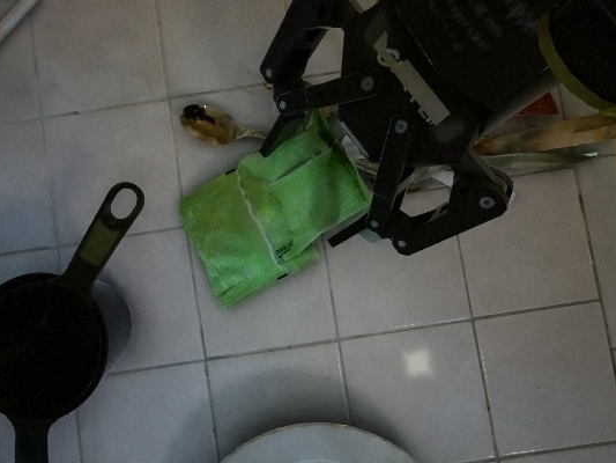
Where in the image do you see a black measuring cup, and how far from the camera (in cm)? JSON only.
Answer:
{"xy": [54, 352], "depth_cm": 20.8}

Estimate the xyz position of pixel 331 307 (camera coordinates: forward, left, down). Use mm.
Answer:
(227, -18, 63)

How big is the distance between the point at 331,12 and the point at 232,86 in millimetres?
132

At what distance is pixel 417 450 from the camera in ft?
0.736

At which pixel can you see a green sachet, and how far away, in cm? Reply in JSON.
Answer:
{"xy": [303, 189], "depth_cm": 20.3}

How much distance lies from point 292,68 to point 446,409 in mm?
278

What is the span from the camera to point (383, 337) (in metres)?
0.227

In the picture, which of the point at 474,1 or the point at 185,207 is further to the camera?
the point at 185,207

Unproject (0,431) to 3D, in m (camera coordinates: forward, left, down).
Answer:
(0.210, 0.257, 0.166)

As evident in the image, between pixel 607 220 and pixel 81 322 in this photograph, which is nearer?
pixel 81 322

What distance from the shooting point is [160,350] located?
21.9 cm

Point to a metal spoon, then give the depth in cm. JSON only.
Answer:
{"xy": [214, 125], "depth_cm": 22.4}

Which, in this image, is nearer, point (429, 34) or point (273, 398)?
point (429, 34)

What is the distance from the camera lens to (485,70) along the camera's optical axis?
9.1 cm

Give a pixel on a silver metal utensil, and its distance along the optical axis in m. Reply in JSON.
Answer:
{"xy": [537, 160], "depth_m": 0.227}

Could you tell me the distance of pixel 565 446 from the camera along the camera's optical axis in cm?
22.9

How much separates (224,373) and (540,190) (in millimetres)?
303

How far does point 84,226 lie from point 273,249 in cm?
16.6

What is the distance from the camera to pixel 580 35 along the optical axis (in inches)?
1.72

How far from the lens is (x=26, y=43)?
0.225m

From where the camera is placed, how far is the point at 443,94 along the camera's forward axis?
0.383 ft
